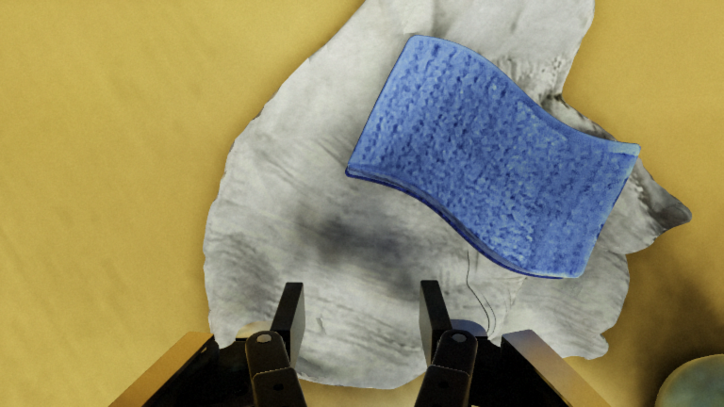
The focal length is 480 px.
**Question:** The blue sponge located at (484, 164) — depth? Tell me briefly.
**Answer:** Close to 0.200 meters.

**Question:** The surface at (191, 167) — depth? Tell me briefly.
**Answer:** Close to 0.246 meters.

**Question:** The surface at (368, 56) — depth? Tell me briefly.
**Answer:** Close to 0.233 meters.

**Question:** The surface at (101, 356) — depth? Tell me briefly.
**Answer:** Close to 0.237 meters.

**Question:** The surface at (23, 8) — depth? Tell me briefly.
**Answer:** Close to 0.254 meters.

